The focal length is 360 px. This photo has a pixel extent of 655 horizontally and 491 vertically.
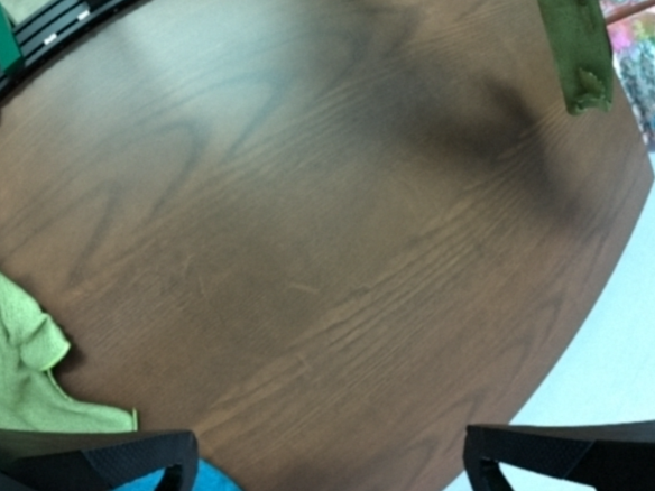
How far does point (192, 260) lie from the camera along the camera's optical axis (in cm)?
31.8

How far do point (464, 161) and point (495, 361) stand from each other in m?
0.27

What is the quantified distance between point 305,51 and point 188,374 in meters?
0.35

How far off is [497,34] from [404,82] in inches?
8.21

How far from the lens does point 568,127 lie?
18.71 inches

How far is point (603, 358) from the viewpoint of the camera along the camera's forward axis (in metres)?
0.43

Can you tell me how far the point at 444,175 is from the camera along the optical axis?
397 millimetres

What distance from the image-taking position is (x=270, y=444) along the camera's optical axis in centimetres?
34.9

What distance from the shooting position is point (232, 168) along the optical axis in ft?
1.07

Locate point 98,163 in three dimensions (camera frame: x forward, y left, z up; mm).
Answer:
(284, 216, 75)

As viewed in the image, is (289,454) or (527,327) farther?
(527,327)

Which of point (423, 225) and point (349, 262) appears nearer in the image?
point (349, 262)

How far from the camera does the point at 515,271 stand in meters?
0.44

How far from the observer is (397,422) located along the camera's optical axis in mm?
395

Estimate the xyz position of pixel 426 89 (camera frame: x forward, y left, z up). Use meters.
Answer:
(0.386, -0.118, 0.184)

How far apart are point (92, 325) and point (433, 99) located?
445mm
